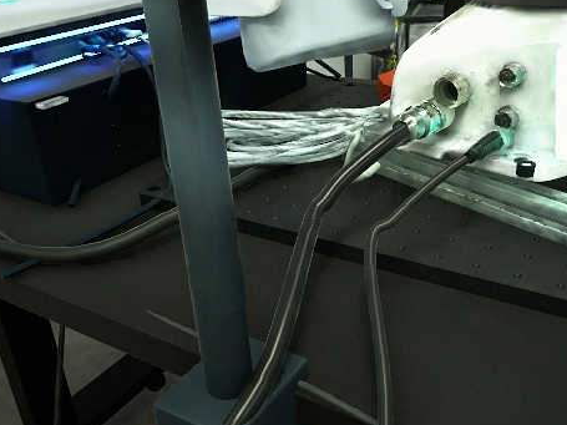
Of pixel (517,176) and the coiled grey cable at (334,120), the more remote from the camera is the coiled grey cable at (334,120).
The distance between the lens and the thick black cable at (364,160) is 40.7 centimetres.
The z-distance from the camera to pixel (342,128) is 54.6 centimetres.
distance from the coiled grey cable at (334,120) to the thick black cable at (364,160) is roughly 17.1 centimetres
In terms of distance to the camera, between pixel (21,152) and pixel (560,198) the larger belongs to pixel (21,152).
